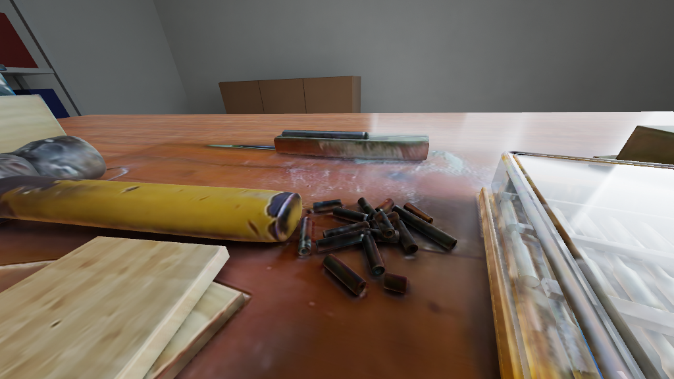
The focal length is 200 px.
From where the picture was taken, the ball peen hammer at pixel (31,170) is about 4.6 in away.
The spot at (500,147) appears at a camera distance of 7.6 in.
Between the long narrow block at pixel (352,148) and the spot at (243,292), the lens is nearest to the spot at (243,292).
Relative to the camera, the wooden block at pixel (192,340) sits at a depth of 2.0 in.
Looking through the camera, the spot at (280,295) is about 2.6 in away.
As the crow flies, the ball peen hammer at pixel (31,170) to the wooden block at pixel (192,340) is 6.4 in.
A straight line from the spot at (298,310) to the long narrow block at pixel (352,148) would be 5.3 in long.
Comparing the spot at (272,225) with the spot at (584,120), the nearer to the camera is the spot at (272,225).
